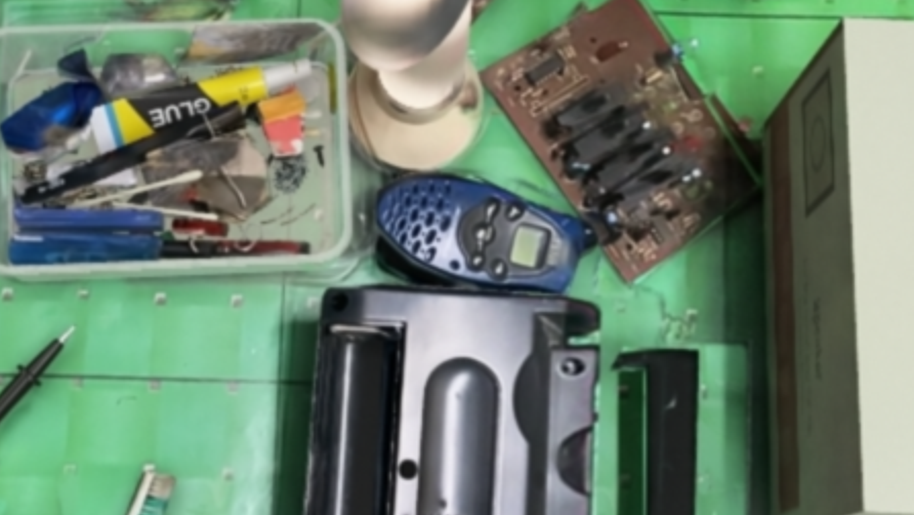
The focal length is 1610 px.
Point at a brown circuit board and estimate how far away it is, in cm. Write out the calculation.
Pixel: (671, 154)
Edge pixels: (555, 27), (702, 231)
Size in the image = √((702 − 555)² + (231 − 27)²) = 251 px
Real size ≈ 13.0 cm
Distance from the camera = focal length × real size ÷ size in the image = 1610 × 13.0 ÷ 251 = 83.4 cm
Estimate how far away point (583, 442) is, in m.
0.720
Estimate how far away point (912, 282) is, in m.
0.655
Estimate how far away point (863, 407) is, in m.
0.639
